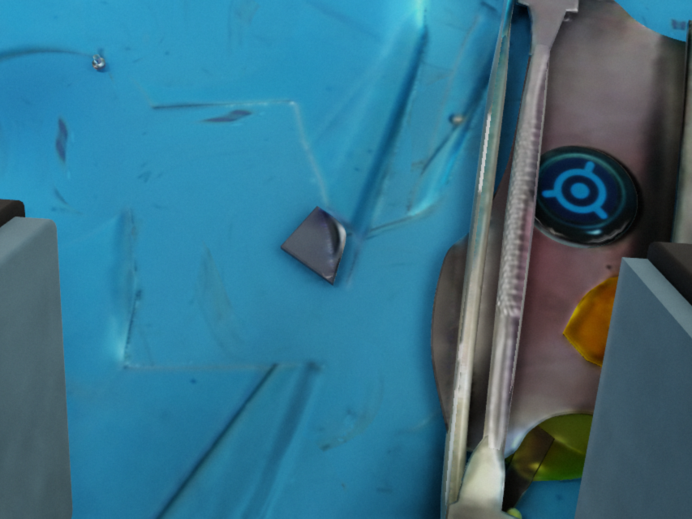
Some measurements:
> Let me know the depth of the small dark grey fragment at (x=311, y=237).
(A) 13.8 cm
(B) 29.7 cm
A
> Could you estimate how far the spot at pixel (x=270, y=220) is from the camera?
(A) 14.2 cm
(B) 9.8 cm
(C) 6.7 cm
(D) 20.6 cm
A
> depth from camera for the spot at pixel (x=624, y=10)
(A) 8.8 cm
(B) 16.0 cm
B
> The spot at pixel (x=593, y=436) nearer to the lens than the spot at pixel (x=114, y=227)?
(A) Yes
(B) No
A
> Length of the straight line joining the spot at pixel (x=593, y=436) and the small dark grey fragment at (x=311, y=237)?
(A) 7.5 cm
(B) 12.9 cm
(C) 4.3 cm
A
